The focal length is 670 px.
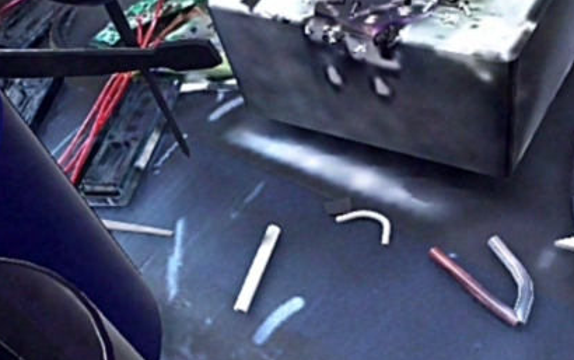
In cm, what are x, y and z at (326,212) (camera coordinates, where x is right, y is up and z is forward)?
(1.9, -1.6, 32.0)

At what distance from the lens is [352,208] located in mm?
319

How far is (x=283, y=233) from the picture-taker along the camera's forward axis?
12.54 inches

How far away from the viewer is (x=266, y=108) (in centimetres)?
34.1

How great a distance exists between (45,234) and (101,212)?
0.512 feet

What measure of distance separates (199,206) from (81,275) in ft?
0.412

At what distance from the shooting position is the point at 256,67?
318 mm

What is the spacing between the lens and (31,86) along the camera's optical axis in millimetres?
437

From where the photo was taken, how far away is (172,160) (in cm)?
36.9

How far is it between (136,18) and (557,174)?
0.278 m

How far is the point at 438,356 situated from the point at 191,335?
10.7 cm

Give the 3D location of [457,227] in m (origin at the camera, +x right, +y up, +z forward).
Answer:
(0.076, -0.021, 0.298)

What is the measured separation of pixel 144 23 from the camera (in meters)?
0.430

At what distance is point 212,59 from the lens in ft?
0.594

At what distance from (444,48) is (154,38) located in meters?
0.231

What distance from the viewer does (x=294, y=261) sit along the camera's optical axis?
307mm

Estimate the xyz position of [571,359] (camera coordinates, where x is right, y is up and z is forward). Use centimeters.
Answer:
(10.6, -6.7, 24.9)

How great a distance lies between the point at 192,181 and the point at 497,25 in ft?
0.580
